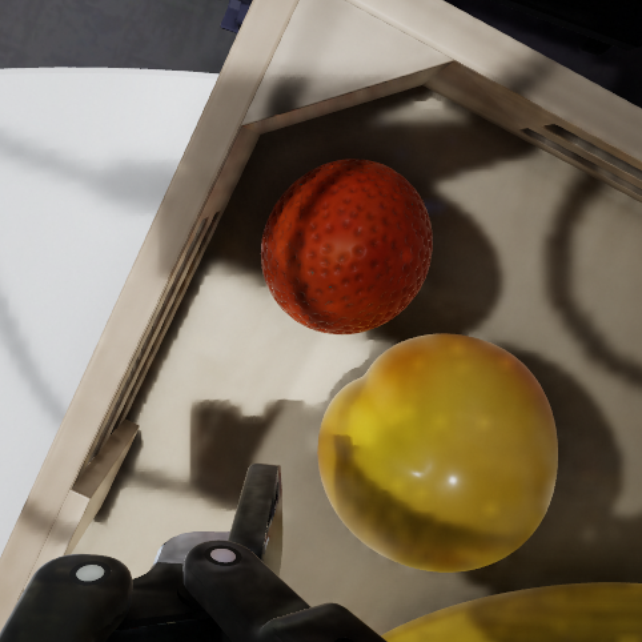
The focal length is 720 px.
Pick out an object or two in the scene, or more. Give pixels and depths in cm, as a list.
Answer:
- small red fruit (329, 265): 15.9 cm

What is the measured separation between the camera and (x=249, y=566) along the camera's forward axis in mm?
107

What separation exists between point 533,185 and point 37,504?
153 millimetres

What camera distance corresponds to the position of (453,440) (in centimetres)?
16.1

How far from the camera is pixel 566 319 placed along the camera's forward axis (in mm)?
209

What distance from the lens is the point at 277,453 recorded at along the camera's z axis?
0.218 m

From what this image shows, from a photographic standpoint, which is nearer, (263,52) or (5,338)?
(263,52)

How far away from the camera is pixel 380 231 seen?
0.520 ft

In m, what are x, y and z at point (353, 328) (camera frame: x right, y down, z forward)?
(0.008, 0.002, 0.174)

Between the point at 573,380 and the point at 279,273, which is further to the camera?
the point at 573,380

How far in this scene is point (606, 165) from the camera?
17.5 cm

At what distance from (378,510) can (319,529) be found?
0.204ft

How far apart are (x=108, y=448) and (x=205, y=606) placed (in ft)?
0.334

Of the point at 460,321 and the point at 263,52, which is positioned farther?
the point at 460,321

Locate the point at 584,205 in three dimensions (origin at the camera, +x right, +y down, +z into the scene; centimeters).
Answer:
(7.2, -3.1, 20.2)

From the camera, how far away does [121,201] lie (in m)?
0.205

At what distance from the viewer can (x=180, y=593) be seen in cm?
10.7

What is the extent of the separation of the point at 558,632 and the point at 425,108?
14.6 cm
